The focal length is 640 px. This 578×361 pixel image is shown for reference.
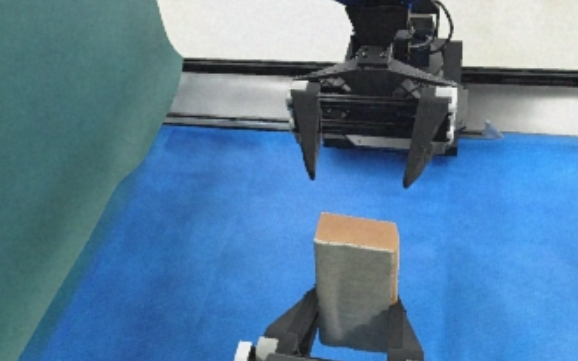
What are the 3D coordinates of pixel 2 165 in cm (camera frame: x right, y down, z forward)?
(-32.2, -1.7, 70.0)

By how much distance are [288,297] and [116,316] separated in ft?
0.680

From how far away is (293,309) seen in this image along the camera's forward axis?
478mm

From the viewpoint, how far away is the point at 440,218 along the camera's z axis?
2.718 feet

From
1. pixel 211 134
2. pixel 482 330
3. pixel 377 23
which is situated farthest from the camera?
pixel 211 134

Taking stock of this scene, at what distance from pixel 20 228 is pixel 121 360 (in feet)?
0.649

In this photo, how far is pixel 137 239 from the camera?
84.4 cm

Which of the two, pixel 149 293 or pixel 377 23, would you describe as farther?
pixel 149 293

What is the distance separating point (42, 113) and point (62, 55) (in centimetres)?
8.4

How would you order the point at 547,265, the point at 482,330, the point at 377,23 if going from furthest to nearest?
the point at 547,265 → the point at 482,330 → the point at 377,23

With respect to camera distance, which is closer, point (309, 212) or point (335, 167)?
point (309, 212)

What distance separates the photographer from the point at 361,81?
1.930 ft

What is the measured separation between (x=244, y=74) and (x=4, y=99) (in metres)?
0.490

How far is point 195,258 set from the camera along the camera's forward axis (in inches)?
31.92

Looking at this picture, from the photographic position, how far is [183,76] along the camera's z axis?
1.127 metres

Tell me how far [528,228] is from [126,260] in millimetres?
507

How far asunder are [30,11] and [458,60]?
636 millimetres

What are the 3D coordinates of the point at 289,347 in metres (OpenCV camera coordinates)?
(0.000, 0.117, 0.446)

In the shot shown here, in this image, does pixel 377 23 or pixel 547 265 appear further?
pixel 547 265

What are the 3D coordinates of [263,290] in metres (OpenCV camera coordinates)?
(-0.031, 0.132, 0.766)

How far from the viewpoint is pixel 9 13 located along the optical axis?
69.2cm

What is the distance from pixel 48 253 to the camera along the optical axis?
78.9 cm

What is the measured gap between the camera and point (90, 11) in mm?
858
